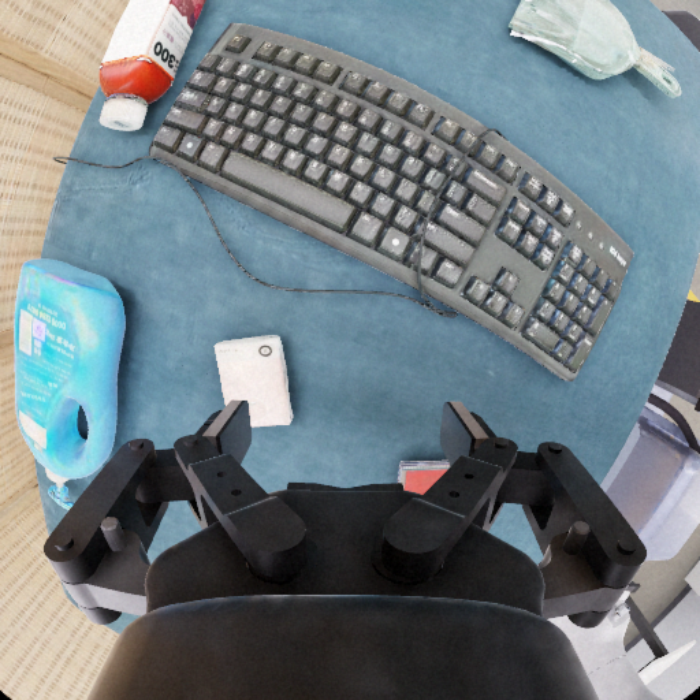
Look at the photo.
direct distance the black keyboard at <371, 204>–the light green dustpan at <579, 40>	29 cm
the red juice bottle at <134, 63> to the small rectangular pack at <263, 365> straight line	28 cm
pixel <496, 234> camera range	25 cm
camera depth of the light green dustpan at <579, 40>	18 cm
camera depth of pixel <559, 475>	8 cm
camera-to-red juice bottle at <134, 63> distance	17 cm
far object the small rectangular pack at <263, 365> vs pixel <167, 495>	the small rectangular pack at <263, 365>
